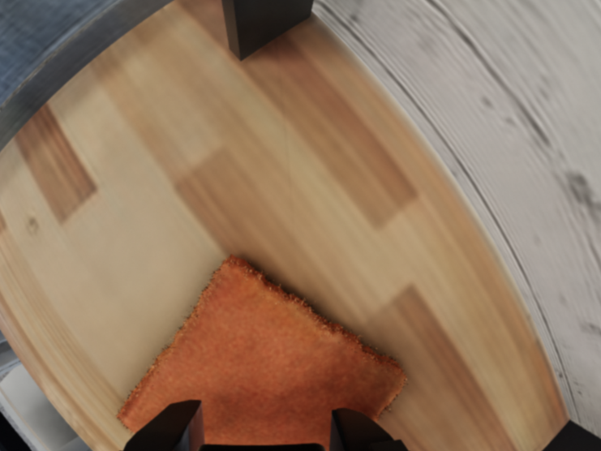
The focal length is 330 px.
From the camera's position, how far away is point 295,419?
133 millimetres

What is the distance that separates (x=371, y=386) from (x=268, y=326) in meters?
0.055

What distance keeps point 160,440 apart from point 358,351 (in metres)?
0.089

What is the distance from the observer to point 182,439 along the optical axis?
0.089m

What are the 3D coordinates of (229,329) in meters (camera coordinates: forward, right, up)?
(0.133, -0.029, -0.044)

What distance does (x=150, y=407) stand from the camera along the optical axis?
129mm

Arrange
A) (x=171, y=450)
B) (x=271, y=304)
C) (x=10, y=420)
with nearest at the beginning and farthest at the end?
1. (x=171, y=450)
2. (x=271, y=304)
3. (x=10, y=420)

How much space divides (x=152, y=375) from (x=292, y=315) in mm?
70

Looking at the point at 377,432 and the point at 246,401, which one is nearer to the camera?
the point at 377,432

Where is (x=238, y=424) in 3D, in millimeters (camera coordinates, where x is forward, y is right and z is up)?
(133, -27, -92)

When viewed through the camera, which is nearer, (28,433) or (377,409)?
(377,409)

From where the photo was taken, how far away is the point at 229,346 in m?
0.133

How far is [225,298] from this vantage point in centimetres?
13.3

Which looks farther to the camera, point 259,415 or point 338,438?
point 259,415

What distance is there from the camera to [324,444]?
0.131m

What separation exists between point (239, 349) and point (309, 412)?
0.043 meters

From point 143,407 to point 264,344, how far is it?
68mm

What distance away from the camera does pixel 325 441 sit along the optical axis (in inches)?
5.17

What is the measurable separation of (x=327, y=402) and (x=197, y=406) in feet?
0.186

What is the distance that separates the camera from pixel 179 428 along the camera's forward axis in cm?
9.4

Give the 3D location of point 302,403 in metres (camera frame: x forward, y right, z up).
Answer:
(0.134, 0.002, -0.079)

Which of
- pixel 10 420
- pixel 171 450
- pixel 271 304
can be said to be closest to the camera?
pixel 171 450

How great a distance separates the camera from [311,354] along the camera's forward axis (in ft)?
0.444
